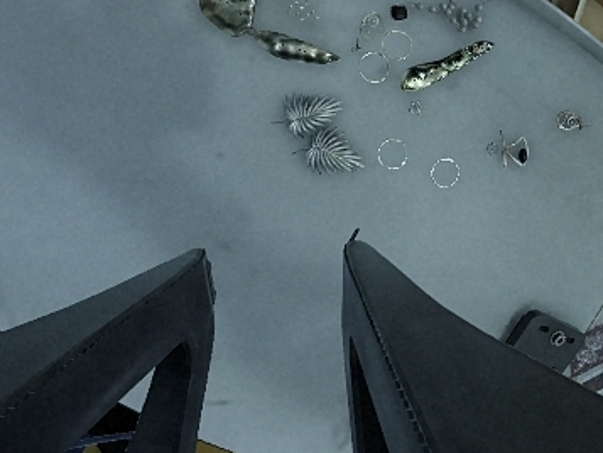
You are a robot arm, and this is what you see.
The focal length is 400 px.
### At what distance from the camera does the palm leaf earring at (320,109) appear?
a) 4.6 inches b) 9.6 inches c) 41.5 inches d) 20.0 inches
b) 9.6 inches

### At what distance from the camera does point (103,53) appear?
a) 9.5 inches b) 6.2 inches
a) 9.5 inches

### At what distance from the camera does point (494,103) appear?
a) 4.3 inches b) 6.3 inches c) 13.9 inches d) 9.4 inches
d) 9.4 inches

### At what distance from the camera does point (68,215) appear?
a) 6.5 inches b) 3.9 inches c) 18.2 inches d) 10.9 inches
d) 10.9 inches

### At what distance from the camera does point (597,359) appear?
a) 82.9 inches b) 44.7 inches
b) 44.7 inches

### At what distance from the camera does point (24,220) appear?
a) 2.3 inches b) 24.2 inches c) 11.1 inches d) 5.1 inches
c) 11.1 inches

